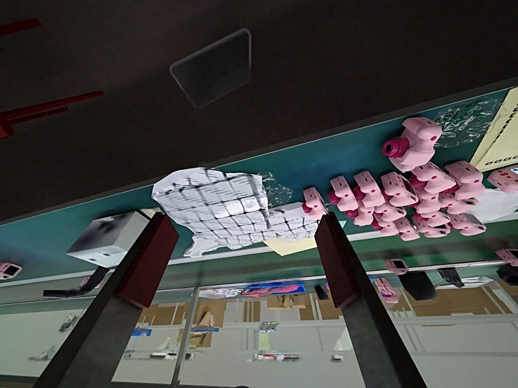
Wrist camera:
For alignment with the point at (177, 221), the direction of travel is left.
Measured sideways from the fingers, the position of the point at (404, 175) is 336 millimeters to the right.
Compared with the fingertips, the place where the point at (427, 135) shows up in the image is higher.
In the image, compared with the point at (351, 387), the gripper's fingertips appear higher.
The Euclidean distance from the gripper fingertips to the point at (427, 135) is 312 millimeters.
